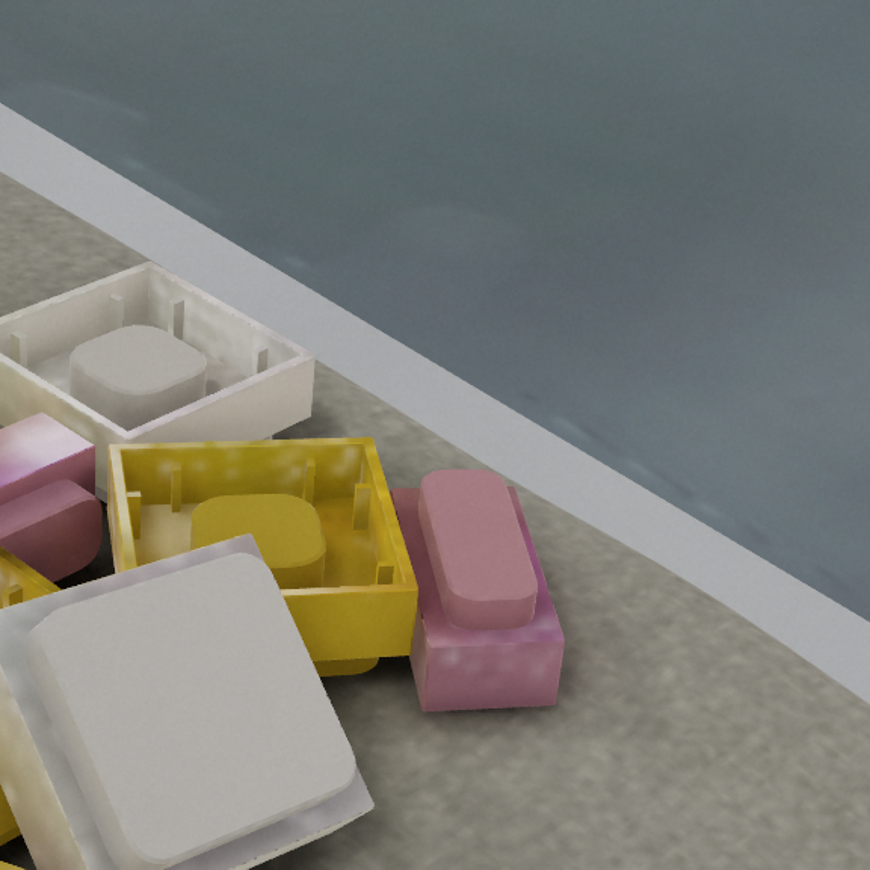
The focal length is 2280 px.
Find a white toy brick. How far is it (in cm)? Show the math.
Location: (213, 771)
Edges: (3, 789), (310, 658)
Apparent size = √((310 − 3)² + (789 − 658)²) = 334 px
Actual size ≈ 3.2 cm
Depth = focal length × actual size ÷ apparent size = 2280 × 3.2 ÷ 334 = 21.8 cm
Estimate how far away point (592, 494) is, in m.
0.40
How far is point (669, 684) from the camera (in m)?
0.28
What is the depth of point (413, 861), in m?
0.24
